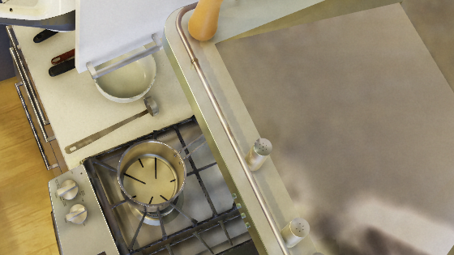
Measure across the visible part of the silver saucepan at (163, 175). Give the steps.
Actual size ≈ 16.6 cm
Opposite edges: (160, 141), (166, 206)
Apparent size = √((166 - 160)² + (206 - 141)²) = 65 px
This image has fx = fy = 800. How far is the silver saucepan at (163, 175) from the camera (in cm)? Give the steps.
Depth = focal length × actual size / apparent size = 800 × 16.6 / 65 = 204.3 cm
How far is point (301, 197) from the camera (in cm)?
133.7
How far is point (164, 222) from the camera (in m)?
2.150
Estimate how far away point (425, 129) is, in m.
1.161
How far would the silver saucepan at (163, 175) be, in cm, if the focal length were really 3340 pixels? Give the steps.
Depth = focal length × actual size / apparent size = 3340 × 16.6 / 65 = 853.0 cm
